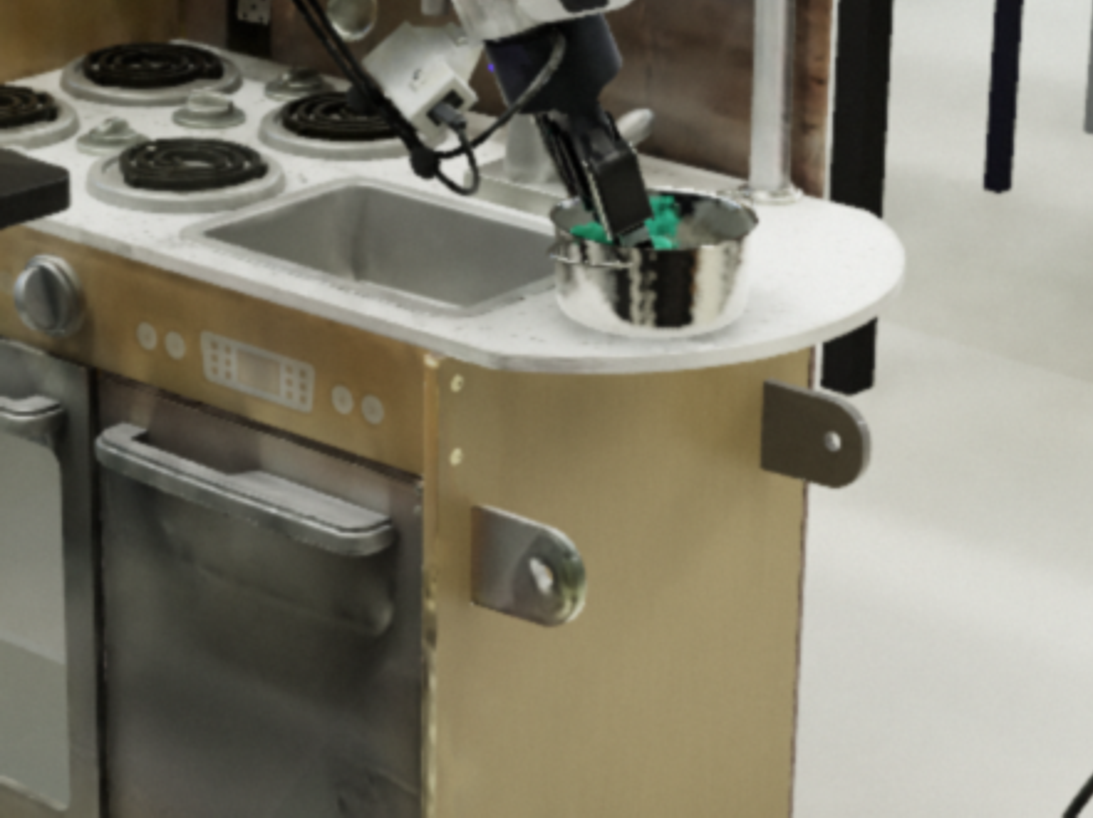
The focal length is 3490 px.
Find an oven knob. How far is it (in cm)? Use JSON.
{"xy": [53, 306], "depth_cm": 231.3}
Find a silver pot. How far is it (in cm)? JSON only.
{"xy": [705, 276], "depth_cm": 209.7}
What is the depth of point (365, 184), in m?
2.391
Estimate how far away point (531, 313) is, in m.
2.153
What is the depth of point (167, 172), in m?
2.356
